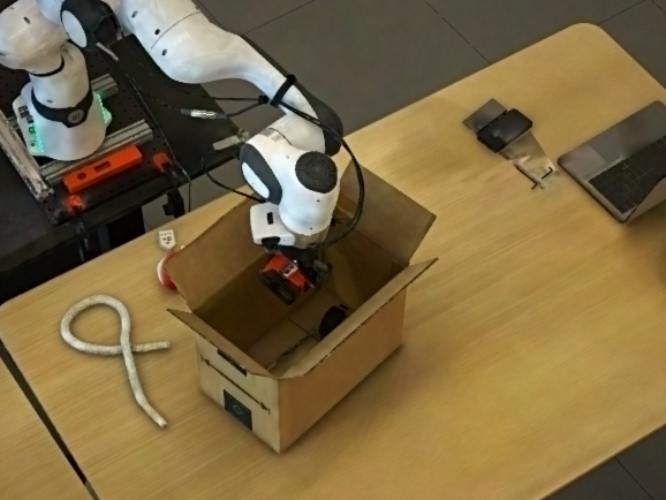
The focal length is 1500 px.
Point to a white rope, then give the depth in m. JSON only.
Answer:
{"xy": [108, 350], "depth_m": 2.835}

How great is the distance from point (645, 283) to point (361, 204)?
2.555 ft

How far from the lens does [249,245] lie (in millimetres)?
2649

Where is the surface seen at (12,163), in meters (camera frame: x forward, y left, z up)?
(3.077, 0.660, 0.179)

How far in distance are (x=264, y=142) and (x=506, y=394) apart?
0.744 meters

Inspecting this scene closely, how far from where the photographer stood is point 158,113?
3.180 metres

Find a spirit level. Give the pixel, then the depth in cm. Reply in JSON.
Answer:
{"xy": [108, 168], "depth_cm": 304.9}

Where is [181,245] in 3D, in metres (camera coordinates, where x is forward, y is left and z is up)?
(3.004, 0.304, 0.008)

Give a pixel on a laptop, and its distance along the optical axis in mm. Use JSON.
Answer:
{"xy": [642, 165], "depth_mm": 3122}

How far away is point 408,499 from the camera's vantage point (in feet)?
8.759

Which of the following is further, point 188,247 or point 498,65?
point 498,65

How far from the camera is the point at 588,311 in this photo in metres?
2.915

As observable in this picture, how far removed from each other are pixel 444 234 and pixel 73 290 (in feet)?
2.454

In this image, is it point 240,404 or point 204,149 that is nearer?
point 240,404

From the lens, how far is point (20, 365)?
9.290ft

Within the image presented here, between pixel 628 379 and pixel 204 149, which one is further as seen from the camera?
pixel 204 149

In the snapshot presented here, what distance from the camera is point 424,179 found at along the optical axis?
10.208 feet

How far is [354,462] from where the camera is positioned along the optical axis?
2713mm

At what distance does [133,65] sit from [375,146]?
564 mm

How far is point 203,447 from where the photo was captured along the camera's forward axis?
2729mm
